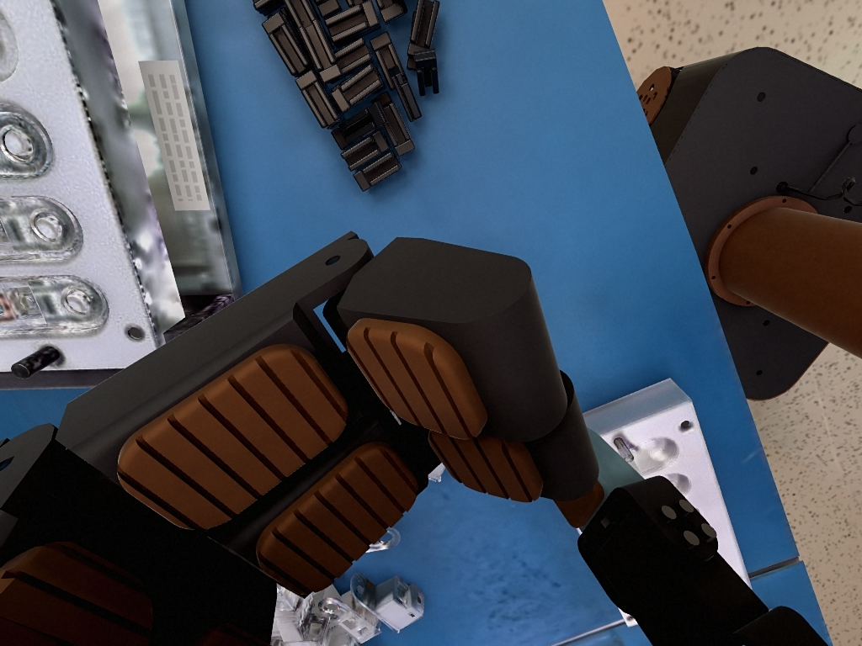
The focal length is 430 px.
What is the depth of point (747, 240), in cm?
68.4
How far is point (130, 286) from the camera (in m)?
0.142
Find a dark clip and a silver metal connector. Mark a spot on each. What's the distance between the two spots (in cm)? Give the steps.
Dark clip: at (327, 111), depth ≈ 15.8 cm
Silver metal connector: at (38, 160), depth ≈ 12.5 cm
Offset in the image plane ≈ 8.2 cm
Depth offset = 15.8 − 12.5 = 3.3 cm
Total distance = √(offset in the image plane² + depth offset²) = √(8.2² + 3.3²) = 8.8 cm
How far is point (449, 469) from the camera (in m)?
0.072
